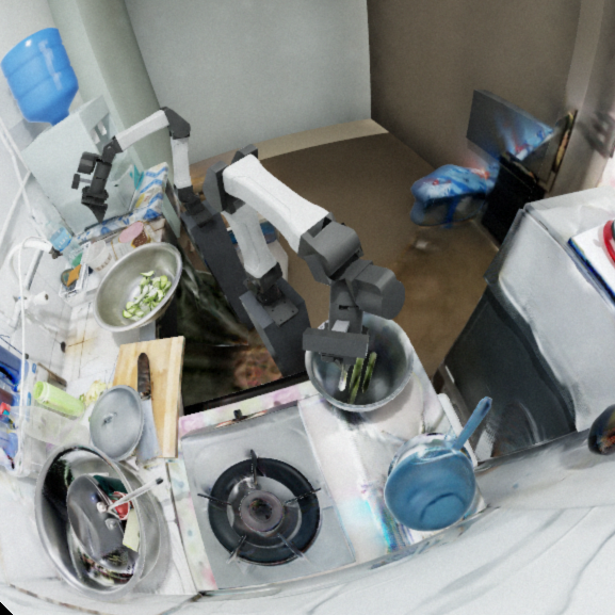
Distance, the wooden cutting board located at (165, 407) to the steel bowl located at (155, 253)?

roughly 530 mm

What's the distance between the blue utensil located at (424, 478) and the large round metal container located at (71, 463)?

roughly 835 mm

Depth to the steel bowl located at (155, 253), please.

roughly 933 mm

